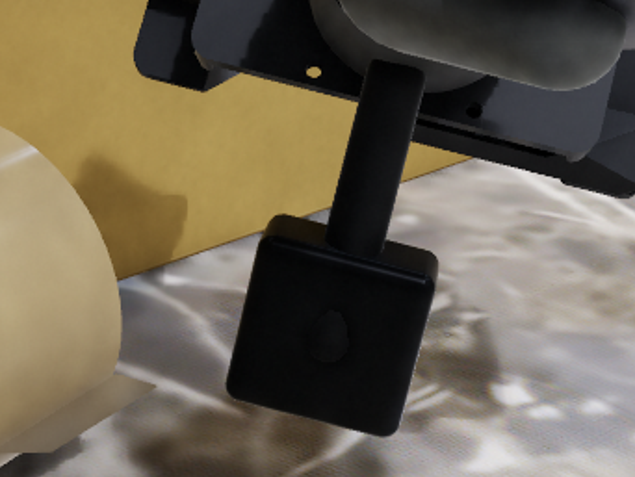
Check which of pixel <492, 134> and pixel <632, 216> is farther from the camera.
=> pixel <632, 216>
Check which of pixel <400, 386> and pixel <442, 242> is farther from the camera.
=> pixel <442, 242>
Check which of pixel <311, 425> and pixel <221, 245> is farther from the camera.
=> pixel <221, 245>
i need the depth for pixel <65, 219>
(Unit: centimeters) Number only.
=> 44.3
